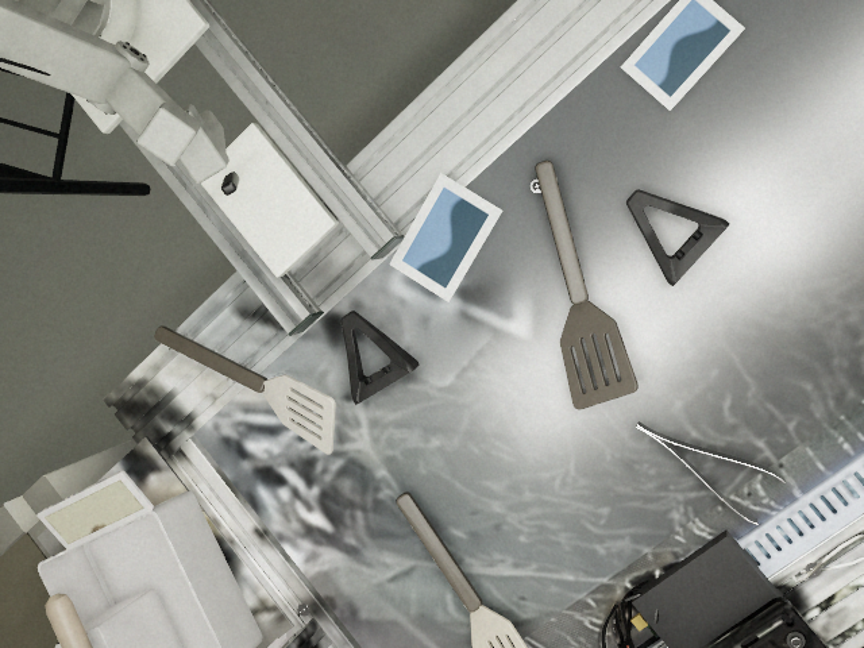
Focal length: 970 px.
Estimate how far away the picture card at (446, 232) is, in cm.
86.8
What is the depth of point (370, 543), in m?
0.918
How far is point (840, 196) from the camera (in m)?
0.771
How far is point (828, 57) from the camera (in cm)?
76.2
